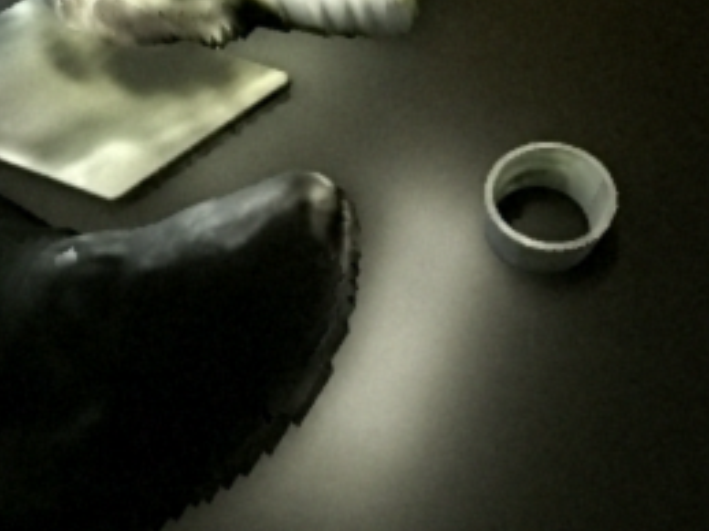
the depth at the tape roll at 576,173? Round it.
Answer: Estimated at 31 centimetres.
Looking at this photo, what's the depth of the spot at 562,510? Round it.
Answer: That's 26 centimetres.
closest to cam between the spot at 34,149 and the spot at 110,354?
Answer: The spot at 110,354, I think.
